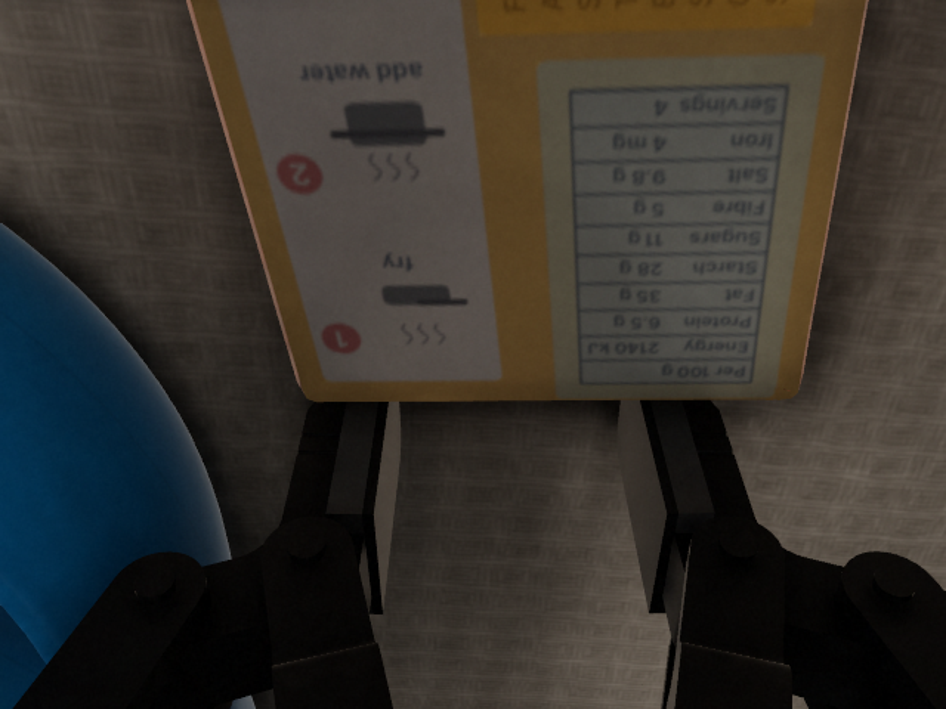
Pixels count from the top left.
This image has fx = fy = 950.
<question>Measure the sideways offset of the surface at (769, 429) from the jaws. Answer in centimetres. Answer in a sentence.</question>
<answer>The left/right gap between the gripper fingers and the surface at (769, 429) measures 4.9 centimetres to the right.</answer>
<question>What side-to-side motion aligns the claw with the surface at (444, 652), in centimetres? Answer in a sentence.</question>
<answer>With respect to the gripper tips, the lateral displacement of the surface at (444, 652) is 1.3 centimetres to the left.</answer>
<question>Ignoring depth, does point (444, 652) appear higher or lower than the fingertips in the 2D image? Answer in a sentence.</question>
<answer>Point (444, 652) is lower in the 2D image.</answer>
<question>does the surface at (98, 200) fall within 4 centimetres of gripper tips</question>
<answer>no</answer>
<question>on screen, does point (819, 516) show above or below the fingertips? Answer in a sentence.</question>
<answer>Point (819, 516) appears below the fingertips in the picture.</answer>
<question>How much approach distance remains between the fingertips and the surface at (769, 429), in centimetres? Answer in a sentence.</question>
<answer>Projected onto the approach axis, the distance from the fingertips to the surface at (769, 429) comes to 1.0 centimetres.</answer>
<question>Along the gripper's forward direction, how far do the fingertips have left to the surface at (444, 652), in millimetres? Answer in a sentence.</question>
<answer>Moving straight along its axis, the tool tip reaches the level of the surface at (444, 652) after 8 millimetres.</answer>
